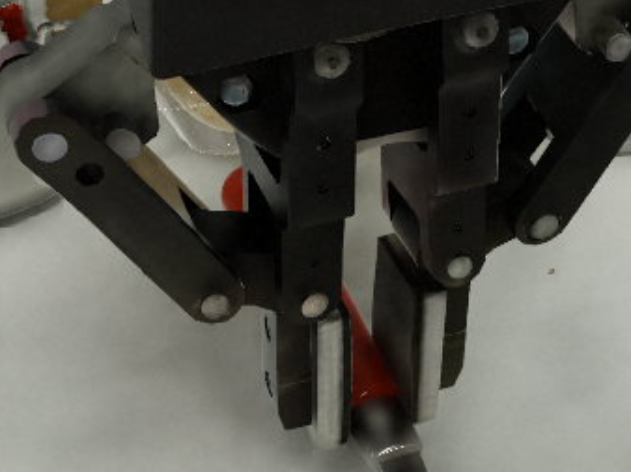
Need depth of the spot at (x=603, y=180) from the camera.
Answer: 41.0 cm
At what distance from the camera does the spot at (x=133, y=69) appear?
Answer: 24.7 cm
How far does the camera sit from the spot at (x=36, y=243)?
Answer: 39.3 cm
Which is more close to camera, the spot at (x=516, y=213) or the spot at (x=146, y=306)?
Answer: the spot at (x=516, y=213)
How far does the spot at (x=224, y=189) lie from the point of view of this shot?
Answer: 36.9 cm
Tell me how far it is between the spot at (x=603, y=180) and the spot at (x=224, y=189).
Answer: 10.9 cm
